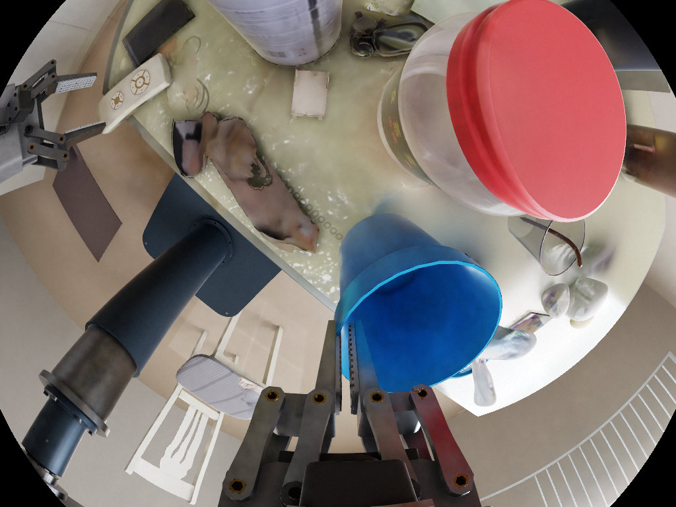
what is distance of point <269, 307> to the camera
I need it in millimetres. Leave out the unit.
1296
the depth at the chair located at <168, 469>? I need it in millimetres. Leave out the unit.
637
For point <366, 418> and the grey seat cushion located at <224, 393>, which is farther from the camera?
grey seat cushion located at <224, 393>
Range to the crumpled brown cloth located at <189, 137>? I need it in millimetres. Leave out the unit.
243
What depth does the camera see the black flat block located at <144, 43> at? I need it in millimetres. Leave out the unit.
181
